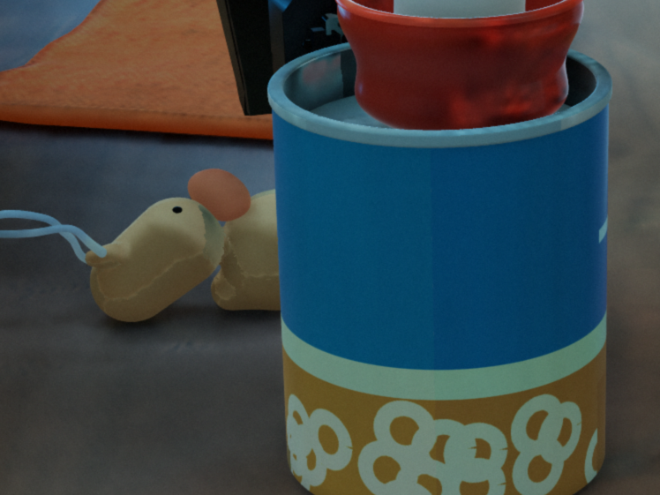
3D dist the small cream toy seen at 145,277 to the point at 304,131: 0.114 m
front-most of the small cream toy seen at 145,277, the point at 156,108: the small cream toy seen at 145,277
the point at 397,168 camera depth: 0.414 m
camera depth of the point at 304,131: 0.424 m
